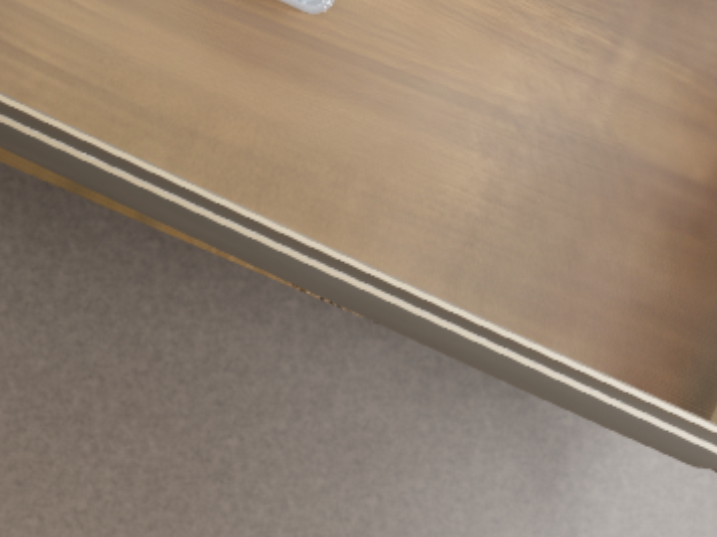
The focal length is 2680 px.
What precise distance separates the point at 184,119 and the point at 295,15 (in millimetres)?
161

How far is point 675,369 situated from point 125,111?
642 millimetres

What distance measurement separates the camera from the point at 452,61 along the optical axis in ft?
9.34

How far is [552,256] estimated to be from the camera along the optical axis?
2.84 meters

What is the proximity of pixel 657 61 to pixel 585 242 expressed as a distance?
20.9cm

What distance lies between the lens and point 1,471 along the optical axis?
3.55m

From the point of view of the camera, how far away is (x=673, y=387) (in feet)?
9.30

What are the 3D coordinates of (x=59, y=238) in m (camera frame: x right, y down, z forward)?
(-0.395, -0.040, 3.565)

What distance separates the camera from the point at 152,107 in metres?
2.83

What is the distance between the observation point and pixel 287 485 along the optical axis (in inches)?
140.00

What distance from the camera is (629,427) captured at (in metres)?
2.61

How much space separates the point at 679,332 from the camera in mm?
2839

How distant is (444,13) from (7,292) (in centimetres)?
95.0

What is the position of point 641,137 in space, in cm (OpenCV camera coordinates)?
(30.1, -13.9, 284.9)

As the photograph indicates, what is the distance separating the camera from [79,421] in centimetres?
355.3

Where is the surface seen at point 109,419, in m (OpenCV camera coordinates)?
(-0.328, 0.200, 3.554)

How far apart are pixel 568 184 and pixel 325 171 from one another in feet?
0.85
